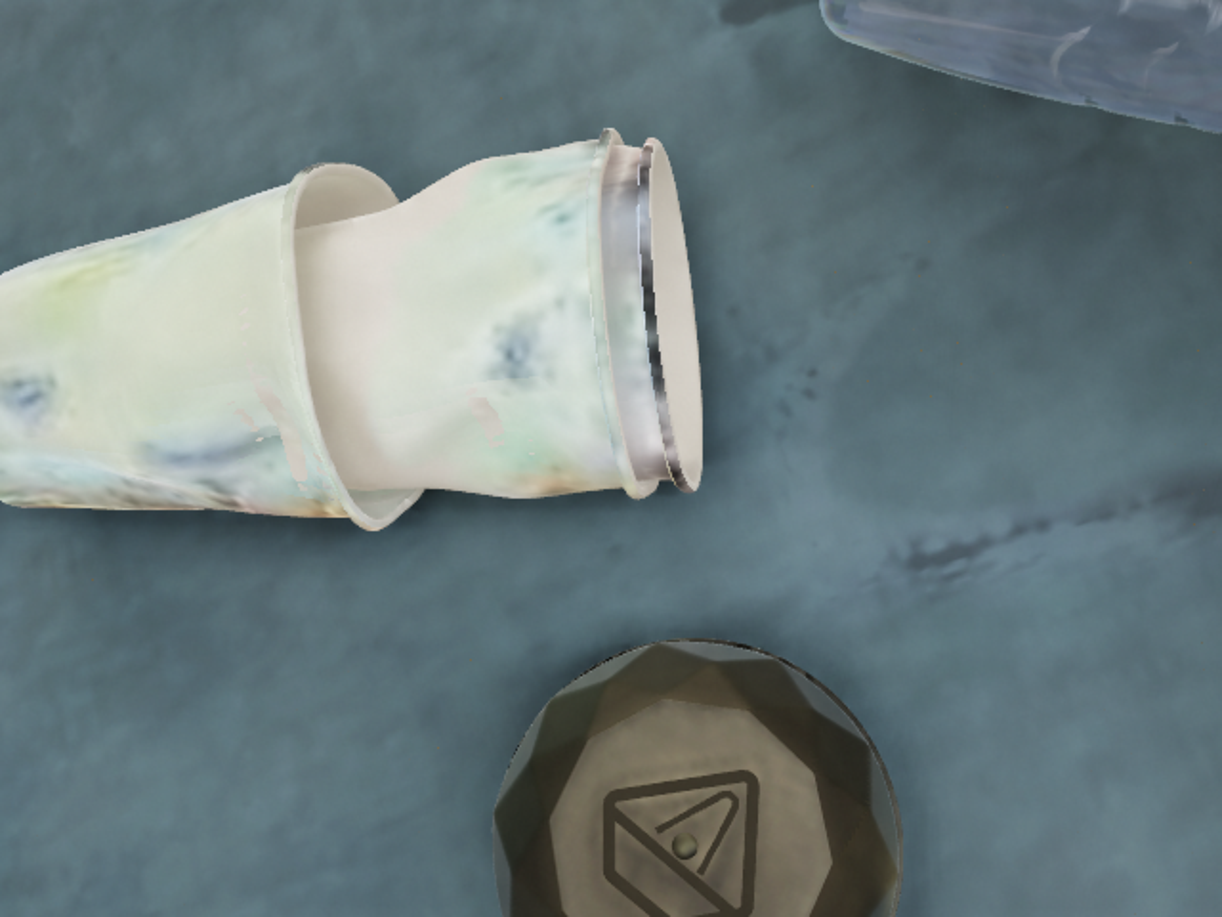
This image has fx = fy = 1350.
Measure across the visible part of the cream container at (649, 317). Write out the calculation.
Physical span ≈ 6.7 cm
Endpoints: (633, 147), (666, 479)
Apparent span = √((666 − 633)² + (479 − 147)²) = 334 px
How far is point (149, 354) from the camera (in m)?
0.258
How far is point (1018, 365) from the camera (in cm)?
31.1
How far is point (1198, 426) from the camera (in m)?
0.304
